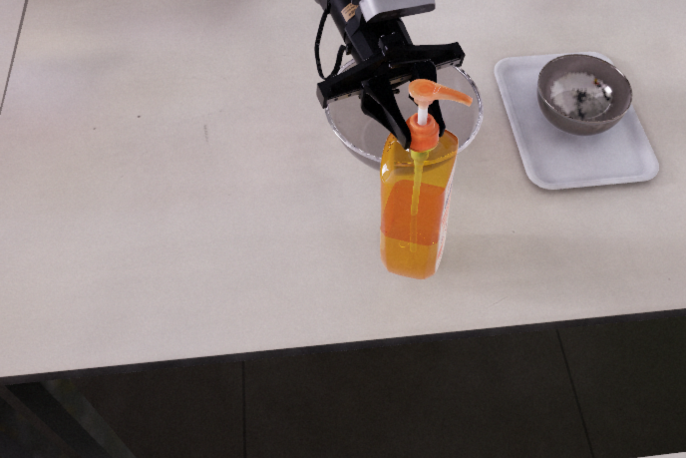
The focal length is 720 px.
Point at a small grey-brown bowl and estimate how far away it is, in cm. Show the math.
Position in the image: (564, 97)
Opposite edges: (536, 87), (631, 103)
Span in pixels = √((631 − 536)² + (103 − 87)²) = 96 px
Physical span ≈ 13.7 cm
Distance = focal length × physical span / span in pixels = 720 × 13.7 / 96 = 102.8 cm
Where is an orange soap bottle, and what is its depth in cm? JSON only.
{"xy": [427, 191], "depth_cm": 73.3}
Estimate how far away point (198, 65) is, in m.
1.119
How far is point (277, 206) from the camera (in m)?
0.974
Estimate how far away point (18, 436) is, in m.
1.096
